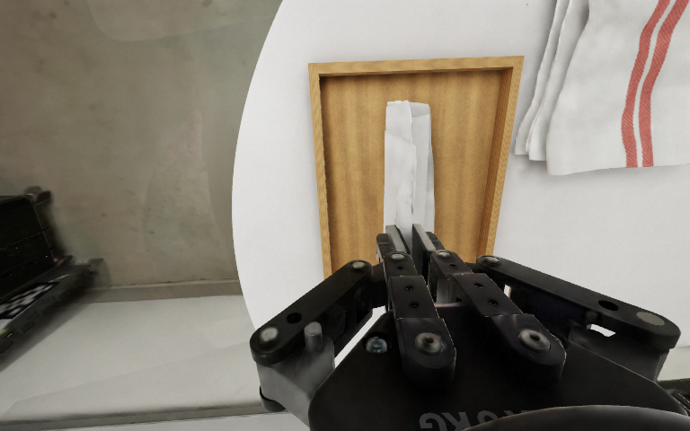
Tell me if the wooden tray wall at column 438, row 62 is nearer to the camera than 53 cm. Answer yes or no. yes
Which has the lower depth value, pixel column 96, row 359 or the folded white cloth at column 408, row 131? the folded white cloth at column 408, row 131
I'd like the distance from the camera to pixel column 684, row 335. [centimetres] 38 cm
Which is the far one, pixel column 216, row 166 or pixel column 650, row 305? pixel column 216, row 166
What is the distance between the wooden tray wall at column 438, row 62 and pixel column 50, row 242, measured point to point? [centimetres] 149 cm
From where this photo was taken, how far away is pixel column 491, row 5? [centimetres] 24 cm
